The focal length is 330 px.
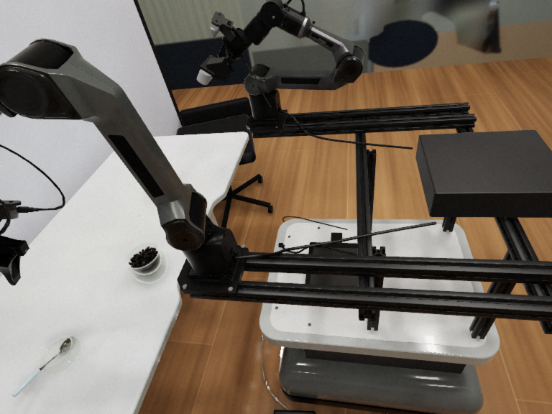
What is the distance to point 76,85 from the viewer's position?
1.250 ft

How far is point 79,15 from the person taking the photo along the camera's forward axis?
1327 millimetres

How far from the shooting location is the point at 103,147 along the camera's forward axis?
4.766 ft

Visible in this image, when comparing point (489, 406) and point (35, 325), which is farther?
point (489, 406)

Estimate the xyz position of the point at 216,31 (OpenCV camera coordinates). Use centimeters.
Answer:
(-15.7, -46.6, 87.7)

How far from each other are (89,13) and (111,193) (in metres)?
0.79

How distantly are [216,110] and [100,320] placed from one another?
1.50m

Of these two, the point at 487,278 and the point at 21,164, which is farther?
the point at 21,164

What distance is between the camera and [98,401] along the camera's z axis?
675 mm

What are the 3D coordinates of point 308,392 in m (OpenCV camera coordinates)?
(0.115, 0.651, 1.159)

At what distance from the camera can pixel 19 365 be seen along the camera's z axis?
2.500 feet

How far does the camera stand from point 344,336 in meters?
0.95

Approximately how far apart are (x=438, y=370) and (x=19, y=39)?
5.733 feet

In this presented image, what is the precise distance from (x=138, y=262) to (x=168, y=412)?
0.84 meters

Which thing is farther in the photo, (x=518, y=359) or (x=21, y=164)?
(x=518, y=359)

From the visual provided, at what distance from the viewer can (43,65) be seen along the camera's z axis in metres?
0.37

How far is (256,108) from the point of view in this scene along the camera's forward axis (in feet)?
3.43
